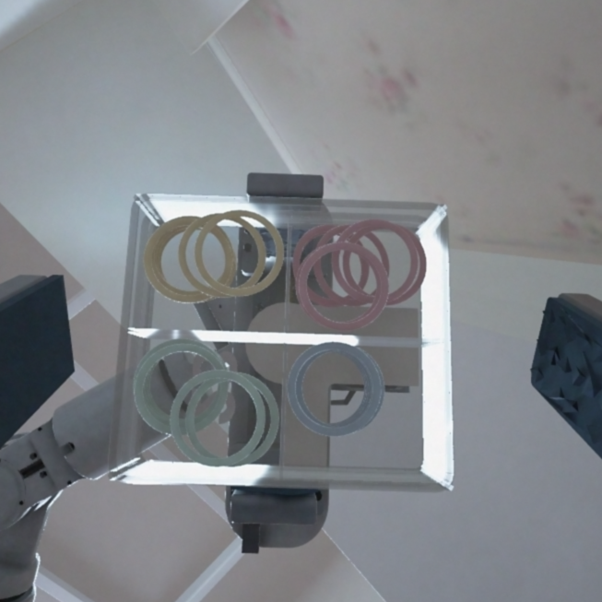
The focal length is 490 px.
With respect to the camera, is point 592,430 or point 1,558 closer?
point 592,430

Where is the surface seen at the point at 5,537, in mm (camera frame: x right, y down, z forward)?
(-282, 225, 461)

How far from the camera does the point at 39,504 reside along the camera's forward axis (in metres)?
0.440

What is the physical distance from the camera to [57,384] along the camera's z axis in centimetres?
9.0

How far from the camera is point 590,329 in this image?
7.9 cm

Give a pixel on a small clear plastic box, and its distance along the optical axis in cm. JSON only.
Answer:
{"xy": [222, 377], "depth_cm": 10.3}

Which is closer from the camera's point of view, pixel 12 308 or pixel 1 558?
pixel 12 308

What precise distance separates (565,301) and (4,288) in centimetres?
9.9

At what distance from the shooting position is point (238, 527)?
0.208 meters

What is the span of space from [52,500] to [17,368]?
47.4cm

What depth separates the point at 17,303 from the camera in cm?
7.6

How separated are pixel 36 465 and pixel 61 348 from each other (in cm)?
39.7

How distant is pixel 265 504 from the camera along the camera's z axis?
4.33 inches

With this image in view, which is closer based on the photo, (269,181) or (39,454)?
(269,181)

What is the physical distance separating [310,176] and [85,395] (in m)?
0.363

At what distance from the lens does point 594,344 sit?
0.077 m

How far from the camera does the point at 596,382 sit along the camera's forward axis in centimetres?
7.7

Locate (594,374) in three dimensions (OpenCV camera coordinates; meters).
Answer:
(0.046, 0.011, 0.077)
